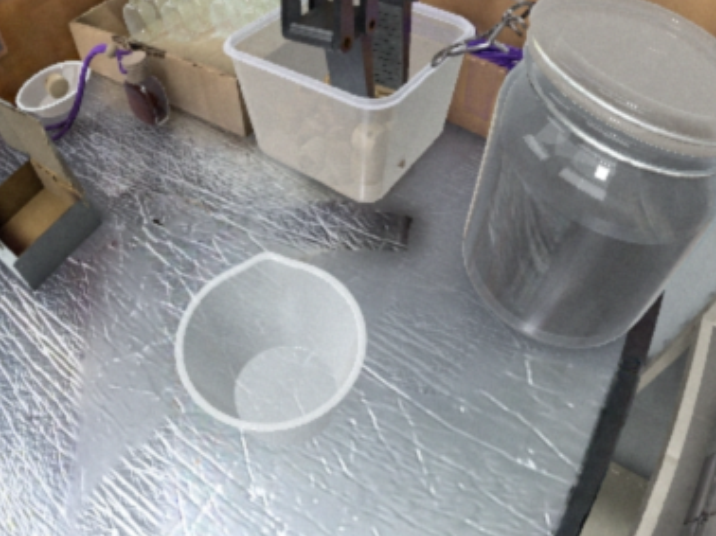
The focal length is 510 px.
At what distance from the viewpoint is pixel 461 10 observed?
394 millimetres

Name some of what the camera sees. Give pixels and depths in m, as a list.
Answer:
- plastic measuring cup (243, 339): 0.233 m
- clear jar (607, 108): 0.149 m
- empty flask (135, 14): 0.392 m

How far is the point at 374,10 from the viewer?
21.2cm

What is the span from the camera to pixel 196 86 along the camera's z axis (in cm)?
32.6

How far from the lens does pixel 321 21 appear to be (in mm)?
209

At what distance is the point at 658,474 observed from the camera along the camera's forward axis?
0.344 m

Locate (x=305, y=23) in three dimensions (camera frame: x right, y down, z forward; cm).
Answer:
(-2.3, -10.8, 20.9)

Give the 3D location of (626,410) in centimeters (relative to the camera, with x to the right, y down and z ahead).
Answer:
(13.6, 7.3, 23.2)

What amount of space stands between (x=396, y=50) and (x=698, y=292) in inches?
15.80

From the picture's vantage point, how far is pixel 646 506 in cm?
33.0

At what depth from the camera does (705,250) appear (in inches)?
16.11

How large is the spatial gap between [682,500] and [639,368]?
19.5 cm

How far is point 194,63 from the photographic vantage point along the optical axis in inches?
12.24

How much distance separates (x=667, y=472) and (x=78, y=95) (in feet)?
1.785
